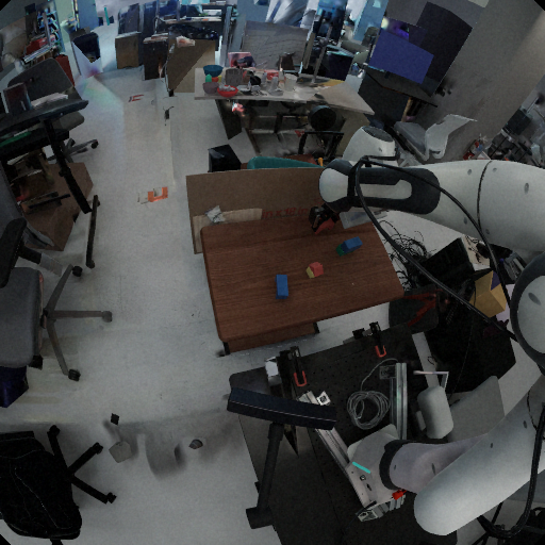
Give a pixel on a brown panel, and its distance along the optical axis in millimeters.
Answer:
[202, 219], 749 millimeters

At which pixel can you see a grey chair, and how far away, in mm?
[16, 231], 546 mm

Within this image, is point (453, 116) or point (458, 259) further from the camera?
point (453, 116)

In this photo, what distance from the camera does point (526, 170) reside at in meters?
0.168

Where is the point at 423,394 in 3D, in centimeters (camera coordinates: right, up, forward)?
(46.0, -37.2, 64.2)

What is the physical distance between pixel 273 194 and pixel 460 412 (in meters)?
1.284

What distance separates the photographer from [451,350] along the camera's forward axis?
1.328m

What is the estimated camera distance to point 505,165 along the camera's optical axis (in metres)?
0.193

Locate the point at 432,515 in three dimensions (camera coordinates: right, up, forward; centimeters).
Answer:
(21.9, -33.3, 19.4)

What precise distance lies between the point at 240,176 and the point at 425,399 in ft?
2.777

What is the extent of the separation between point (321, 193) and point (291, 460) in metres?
0.637

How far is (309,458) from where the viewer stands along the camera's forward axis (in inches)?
21.93

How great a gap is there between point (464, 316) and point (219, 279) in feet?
4.596

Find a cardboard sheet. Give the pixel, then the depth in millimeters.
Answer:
[276,194], 762 millimeters

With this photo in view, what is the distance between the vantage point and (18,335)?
0.604m

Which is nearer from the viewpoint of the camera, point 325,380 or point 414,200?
point 414,200

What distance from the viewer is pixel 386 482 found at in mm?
396

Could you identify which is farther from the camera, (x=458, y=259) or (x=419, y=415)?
(x=458, y=259)

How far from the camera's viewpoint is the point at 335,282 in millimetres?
748

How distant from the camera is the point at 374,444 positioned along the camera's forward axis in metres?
0.505
